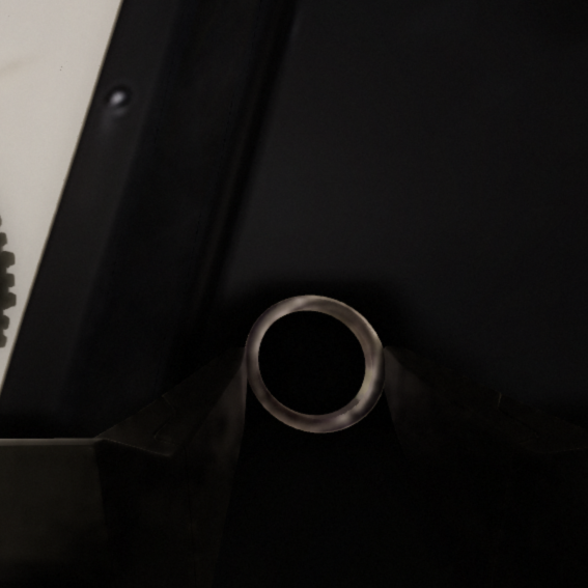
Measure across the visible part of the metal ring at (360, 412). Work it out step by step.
True size ≈ 3.5 cm
Opposite edges: (314, 295), (314, 432)
Size in pixels = 432 - 295 = 137 px
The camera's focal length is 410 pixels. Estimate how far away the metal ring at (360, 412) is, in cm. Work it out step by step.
Depth = focal length × true size / size in pixels = 410 × 3.5 / 137 = 10.5 cm
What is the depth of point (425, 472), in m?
0.083
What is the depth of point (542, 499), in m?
0.052
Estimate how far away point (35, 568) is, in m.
0.039
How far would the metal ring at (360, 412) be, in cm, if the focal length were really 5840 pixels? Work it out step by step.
Depth = focal length × true size / size in pixels = 5840 × 3.5 / 137 = 149.2 cm
